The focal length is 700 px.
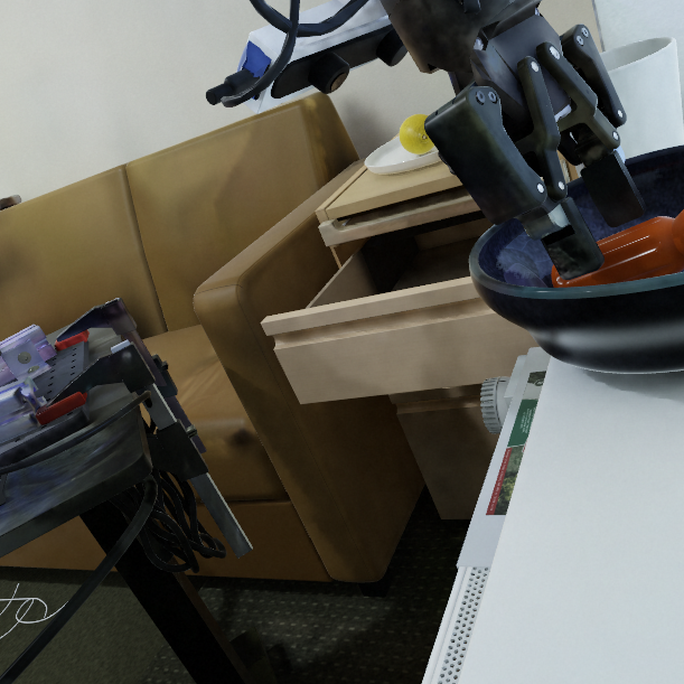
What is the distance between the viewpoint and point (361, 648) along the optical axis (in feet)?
4.097

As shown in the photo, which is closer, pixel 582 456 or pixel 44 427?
pixel 582 456

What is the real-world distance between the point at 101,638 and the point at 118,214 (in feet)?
3.419

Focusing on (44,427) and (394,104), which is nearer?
(44,427)

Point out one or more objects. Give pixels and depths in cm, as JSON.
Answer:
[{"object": "black cord", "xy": [118, 414], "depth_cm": 59.2}]

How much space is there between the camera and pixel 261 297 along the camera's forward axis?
109.6 cm

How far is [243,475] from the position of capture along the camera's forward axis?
126.6cm

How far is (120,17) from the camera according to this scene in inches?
74.63

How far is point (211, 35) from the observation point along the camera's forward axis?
182.1 cm

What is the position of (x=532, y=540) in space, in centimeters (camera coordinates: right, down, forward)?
(7.4, 7.7, 27.0)

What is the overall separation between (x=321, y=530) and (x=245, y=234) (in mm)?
738

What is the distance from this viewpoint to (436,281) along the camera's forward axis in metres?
1.147

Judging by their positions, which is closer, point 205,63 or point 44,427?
point 44,427

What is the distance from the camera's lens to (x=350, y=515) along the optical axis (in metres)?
1.229

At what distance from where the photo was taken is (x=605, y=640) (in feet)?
0.726

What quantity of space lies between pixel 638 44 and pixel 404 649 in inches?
40.29

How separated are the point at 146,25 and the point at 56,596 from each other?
4.987ft

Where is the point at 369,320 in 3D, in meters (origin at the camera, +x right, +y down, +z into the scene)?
(0.036, -0.027, 0.886)
